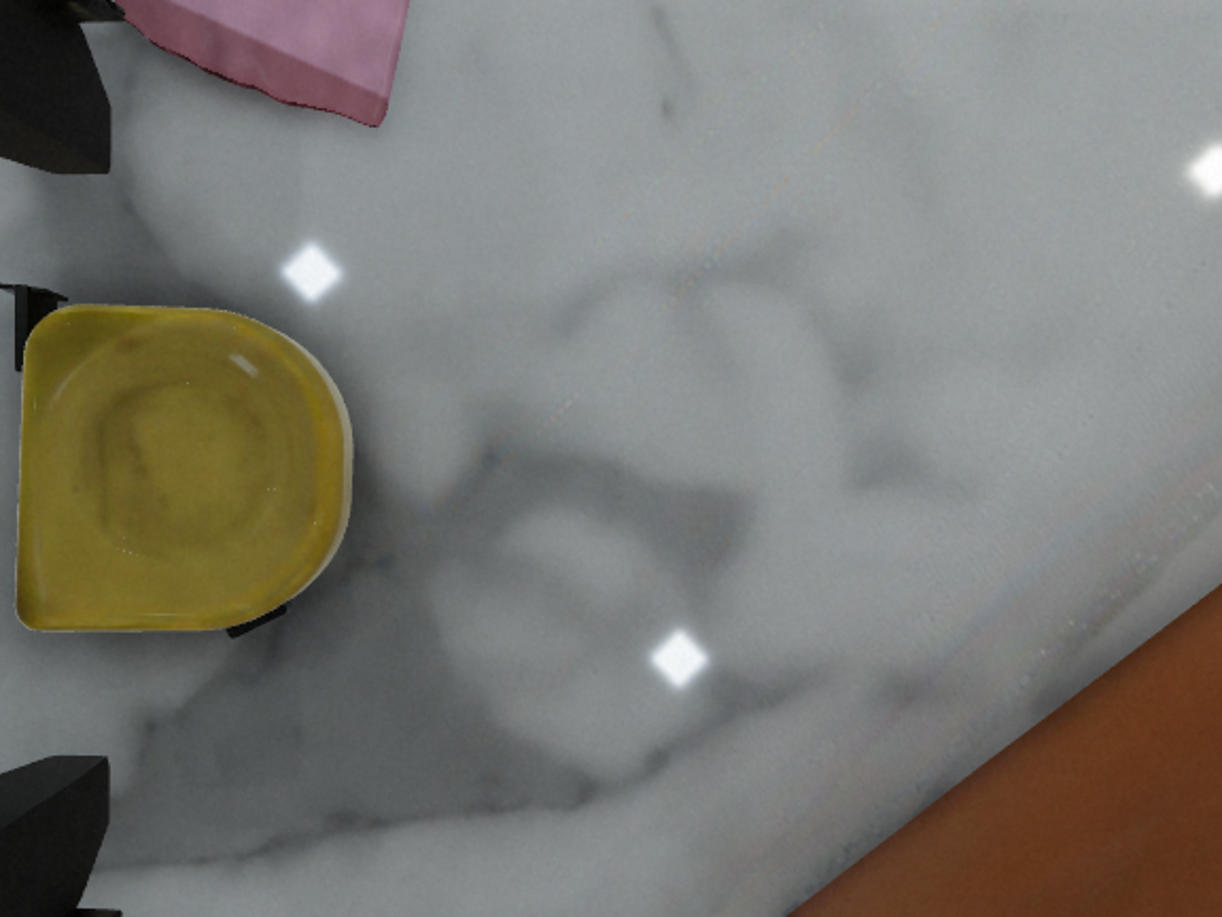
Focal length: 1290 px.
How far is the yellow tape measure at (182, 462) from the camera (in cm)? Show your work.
Physical size ~ 5.0 cm
Endpoints: (19, 457), (351, 468)
Size in pixels = sqrt((351 - 19)**2 + (468 - 457)**2) = 332 px
Depth = focal length * physical size / size in pixels = 1290 * 5.0 / 332 = 19.4 cm
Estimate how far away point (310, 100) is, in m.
0.22
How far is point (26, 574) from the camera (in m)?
0.20
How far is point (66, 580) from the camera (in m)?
0.20
